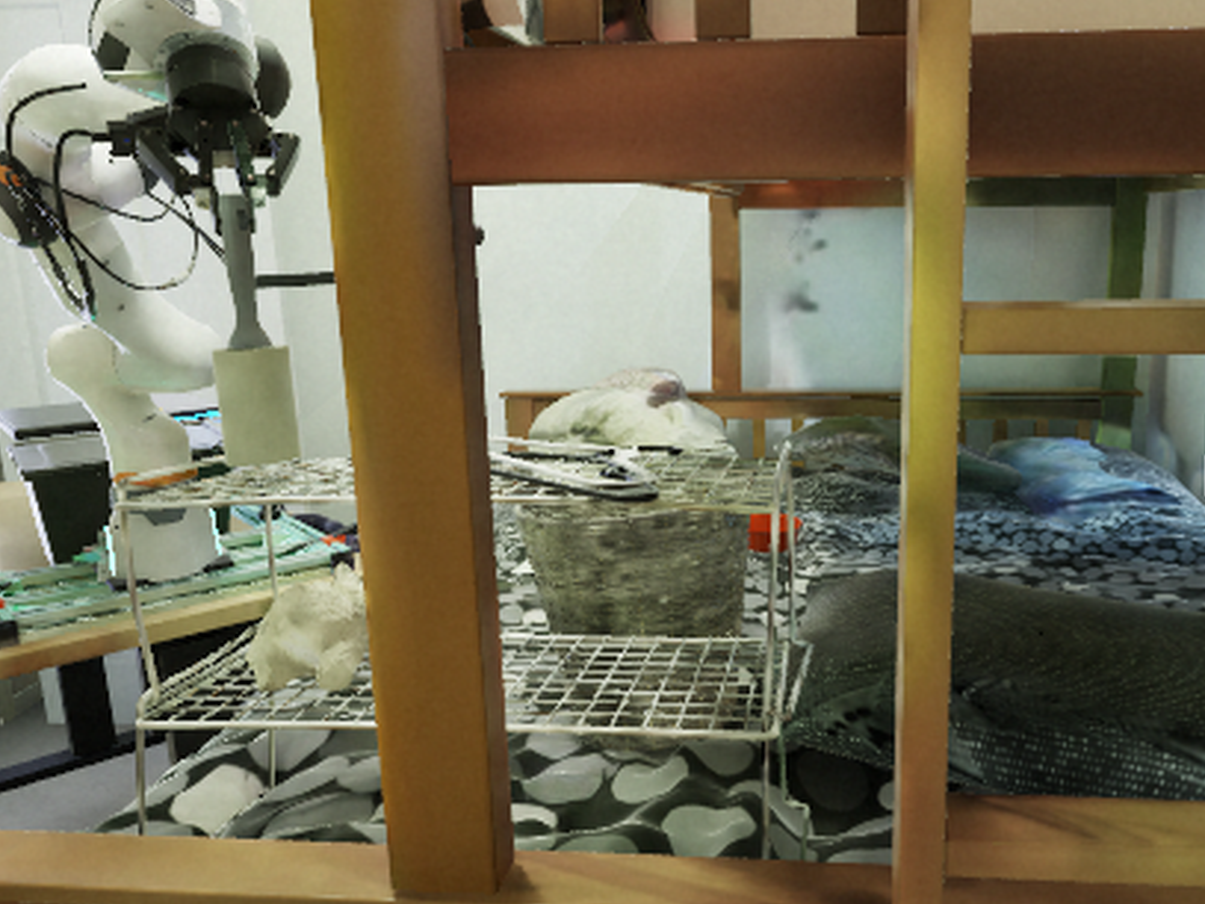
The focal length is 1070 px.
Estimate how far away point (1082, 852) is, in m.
0.59
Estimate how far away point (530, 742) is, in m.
1.20
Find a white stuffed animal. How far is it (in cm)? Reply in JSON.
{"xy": [320, 633], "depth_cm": 95.7}
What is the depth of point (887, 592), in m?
1.37
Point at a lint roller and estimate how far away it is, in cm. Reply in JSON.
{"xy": [267, 420], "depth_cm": 92.9}
